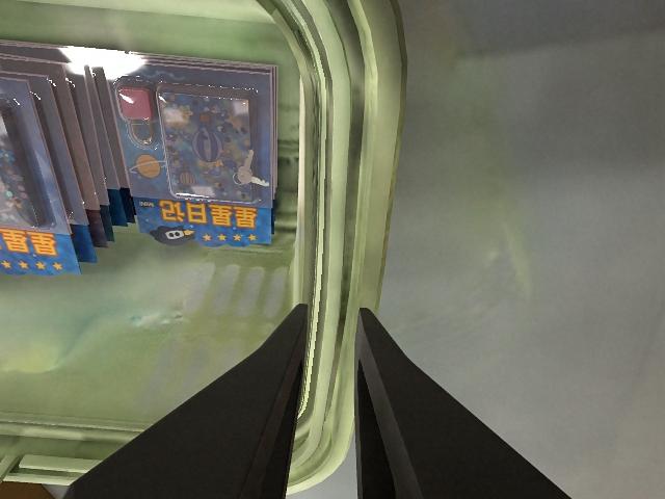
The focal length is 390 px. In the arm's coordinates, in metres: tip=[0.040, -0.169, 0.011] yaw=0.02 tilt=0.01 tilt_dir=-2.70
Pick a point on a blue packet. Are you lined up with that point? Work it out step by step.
Blue packet: at (190, 177)
Where the gripper would land: (333, 296)
Offset right in the image ≈ -0.096 m
Offset up in the image ≈ -0.016 m (measured in the arm's xy plane; from this camera angle, the point appears above the landing spot)
Image right, in the arm's axes = (cos(yaw), sin(yaw)) = (cos(0.02), sin(0.02)) = (1.000, 0.020)
Image up, in the arm's axes = (-sin(yaw), cos(yaw)) = (-0.020, 1.000)
Move = offset right × image right + offset up × image up = -0.096 × (1.000, 0.020) + (-0.016) × (-0.020, 1.000) = (-0.096, -0.018) m
New position = tip + move = (0.040, -0.169) + (-0.096, -0.018) = (-0.056, -0.187) m
Length of the move = √((-0.096)² + (-0.018)²) = 0.098 m
Lined up (within 0.02 m)? 0.098 ≥ 0.02, so no
